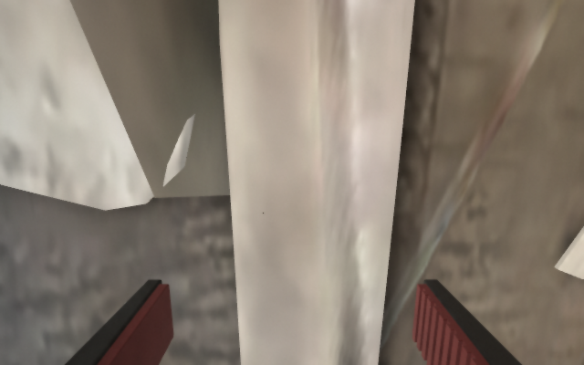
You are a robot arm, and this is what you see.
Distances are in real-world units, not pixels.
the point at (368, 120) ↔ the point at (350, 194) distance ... 3.0 cm
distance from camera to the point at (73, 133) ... 12.4 cm
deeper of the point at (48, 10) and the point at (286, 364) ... The point at (286, 364)
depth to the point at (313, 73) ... 11.4 cm
